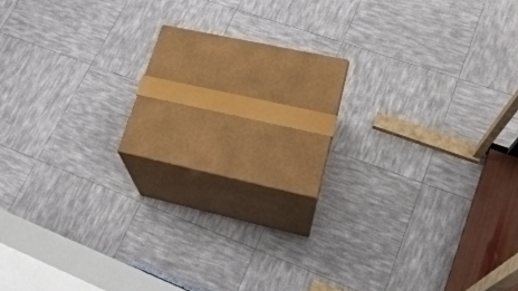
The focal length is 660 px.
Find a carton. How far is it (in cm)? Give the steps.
Pixel: (222, 134)
Edges: (134, 103), (330, 149)
Apparent size = √((330 − 134)² + (149 − 103)²) = 201 px
Physical size ≈ 41.9 cm
Distance from the camera = focal length × physical size ÷ apparent size = 660 × 41.9 ÷ 201 = 137.6 cm
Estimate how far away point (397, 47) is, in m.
1.71
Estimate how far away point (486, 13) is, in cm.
172.2
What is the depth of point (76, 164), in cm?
168.6
